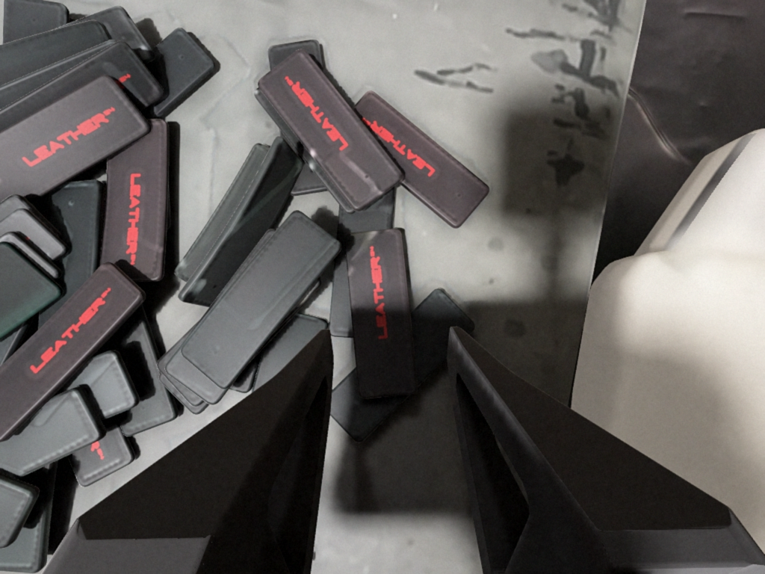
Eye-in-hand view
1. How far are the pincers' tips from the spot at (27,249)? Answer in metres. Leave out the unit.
0.132
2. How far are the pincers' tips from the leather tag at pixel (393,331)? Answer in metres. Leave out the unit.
0.019
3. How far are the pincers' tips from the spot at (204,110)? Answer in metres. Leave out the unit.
0.124
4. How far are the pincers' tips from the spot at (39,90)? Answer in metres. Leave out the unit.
0.150
